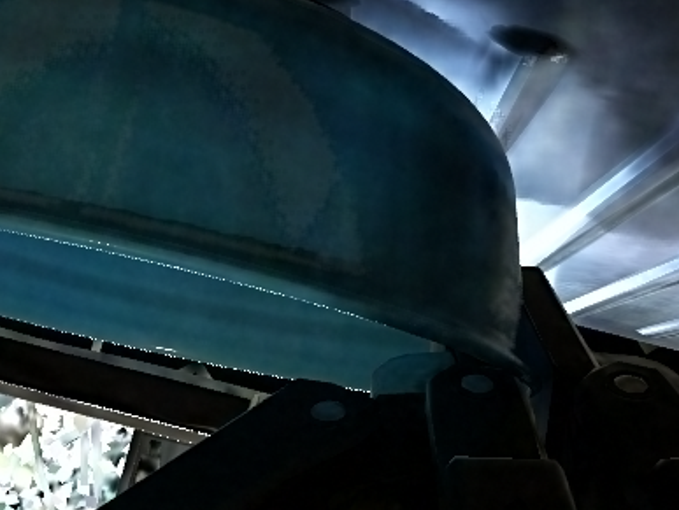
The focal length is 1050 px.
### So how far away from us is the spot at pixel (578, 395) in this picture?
That's 0.127 meters.

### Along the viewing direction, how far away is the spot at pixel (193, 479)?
Around 0.107 meters.

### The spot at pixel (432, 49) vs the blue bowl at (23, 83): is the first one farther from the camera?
Yep

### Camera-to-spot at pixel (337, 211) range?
Somewhere near 0.108 meters.

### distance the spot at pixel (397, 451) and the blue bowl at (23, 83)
They're about 0.058 meters apart.

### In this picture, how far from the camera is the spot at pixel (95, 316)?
Depth: 0.204 meters.

